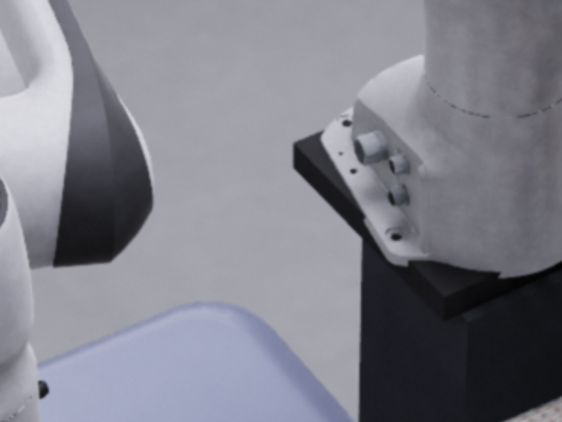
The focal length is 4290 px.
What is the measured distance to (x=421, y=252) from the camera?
10.281ft

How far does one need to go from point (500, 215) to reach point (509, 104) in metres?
0.101

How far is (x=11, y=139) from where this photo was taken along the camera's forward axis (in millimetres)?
2313

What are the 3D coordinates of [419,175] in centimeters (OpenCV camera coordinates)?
(10.0, -2.5, 309.4)

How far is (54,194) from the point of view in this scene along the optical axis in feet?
7.582

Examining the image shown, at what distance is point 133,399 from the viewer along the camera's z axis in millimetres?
3610

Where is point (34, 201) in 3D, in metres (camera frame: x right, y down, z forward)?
(-0.133, -0.005, 2.309)

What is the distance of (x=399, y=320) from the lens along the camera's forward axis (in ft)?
10.563

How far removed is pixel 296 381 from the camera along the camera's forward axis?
3.629 meters

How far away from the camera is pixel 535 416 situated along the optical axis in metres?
3.044

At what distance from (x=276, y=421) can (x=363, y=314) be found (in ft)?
1.116

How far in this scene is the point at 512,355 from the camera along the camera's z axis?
124.94 inches

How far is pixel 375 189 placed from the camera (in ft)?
10.454

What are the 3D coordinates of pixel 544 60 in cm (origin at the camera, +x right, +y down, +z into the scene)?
(18.6, -10.6, 302.0)

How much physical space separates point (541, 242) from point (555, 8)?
20.5 centimetres
